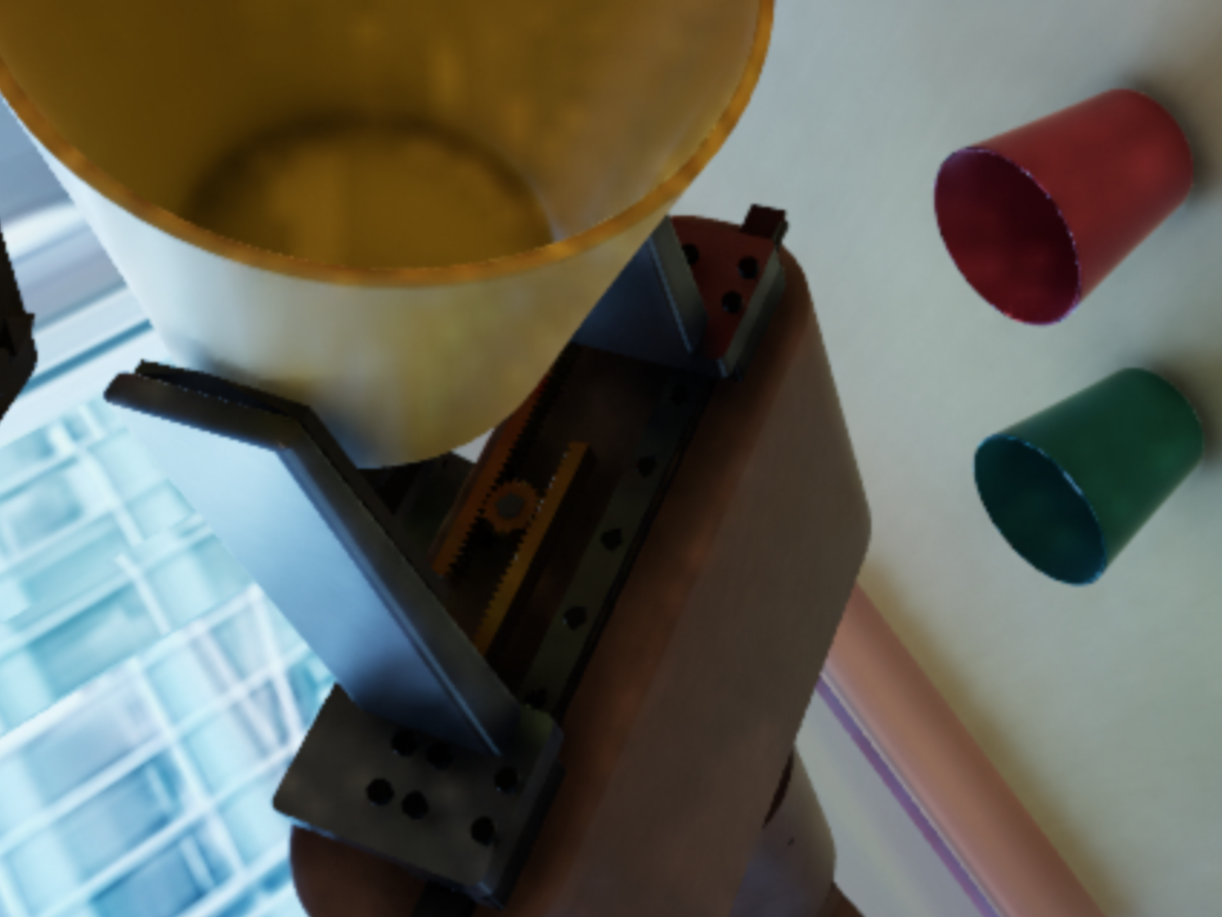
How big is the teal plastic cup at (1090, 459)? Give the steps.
True size ≈ 10.1 cm
Endpoints: (1008, 543), (1168, 382)
Apparent size = √((1168 − 1008)² + (543 − 382)²) = 227 px
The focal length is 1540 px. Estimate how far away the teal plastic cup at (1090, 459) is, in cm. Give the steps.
Depth = focal length × true size / apparent size = 1540 × 10.1 / 227 = 68.5 cm
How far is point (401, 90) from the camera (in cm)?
21.9
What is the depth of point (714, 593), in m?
0.274
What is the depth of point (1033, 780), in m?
0.975
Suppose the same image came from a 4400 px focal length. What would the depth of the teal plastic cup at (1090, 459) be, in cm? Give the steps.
Depth = focal length × true size / apparent size = 4400 × 10.1 / 227 = 195.8 cm
